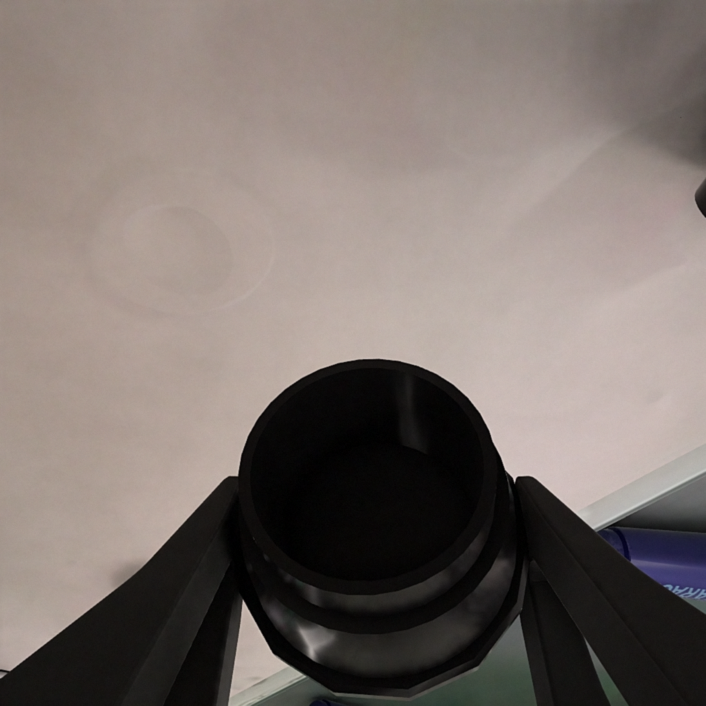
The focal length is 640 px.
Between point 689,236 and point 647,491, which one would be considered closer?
point 689,236

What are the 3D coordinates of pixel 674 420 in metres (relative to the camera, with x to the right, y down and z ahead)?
(0.133, 0.028, 0.267)

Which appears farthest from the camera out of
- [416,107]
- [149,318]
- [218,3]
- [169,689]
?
[149,318]

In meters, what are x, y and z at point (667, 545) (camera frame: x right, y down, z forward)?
(0.162, 0.099, 0.332)

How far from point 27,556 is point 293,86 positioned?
0.259m

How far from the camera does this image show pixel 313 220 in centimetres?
18.8

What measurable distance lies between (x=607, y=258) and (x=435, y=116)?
77 mm

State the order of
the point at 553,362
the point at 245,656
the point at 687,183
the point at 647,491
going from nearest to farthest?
the point at 687,183 < the point at 553,362 < the point at 647,491 < the point at 245,656

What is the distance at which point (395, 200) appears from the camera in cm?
18.5

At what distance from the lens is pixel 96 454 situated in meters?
0.256

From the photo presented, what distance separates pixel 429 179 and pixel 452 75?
0.095 feet

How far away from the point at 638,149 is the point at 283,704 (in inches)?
19.20

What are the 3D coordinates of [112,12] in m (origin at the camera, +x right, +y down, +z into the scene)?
(-0.055, -0.077, 0.146)

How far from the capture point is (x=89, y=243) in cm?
18.8

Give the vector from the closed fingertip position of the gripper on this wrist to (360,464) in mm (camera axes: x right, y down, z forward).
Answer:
(-3, -7, -2)

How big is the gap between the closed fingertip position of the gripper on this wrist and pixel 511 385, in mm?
136

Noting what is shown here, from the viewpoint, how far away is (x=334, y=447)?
0.387 ft

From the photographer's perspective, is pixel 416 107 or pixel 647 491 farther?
pixel 647 491

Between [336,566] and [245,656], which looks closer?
[336,566]

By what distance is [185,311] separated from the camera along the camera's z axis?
8.20 inches

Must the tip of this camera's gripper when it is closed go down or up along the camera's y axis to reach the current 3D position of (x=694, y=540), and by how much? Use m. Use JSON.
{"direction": "down", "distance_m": 0.071}

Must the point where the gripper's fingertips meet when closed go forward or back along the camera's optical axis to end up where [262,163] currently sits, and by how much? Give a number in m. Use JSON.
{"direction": "forward", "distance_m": 0.054}

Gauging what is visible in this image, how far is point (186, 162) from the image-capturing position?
0.173 m

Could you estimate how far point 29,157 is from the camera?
169mm

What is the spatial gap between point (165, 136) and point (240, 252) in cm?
4.0

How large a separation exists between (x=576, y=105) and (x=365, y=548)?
0.128 m

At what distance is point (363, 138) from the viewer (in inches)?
6.75
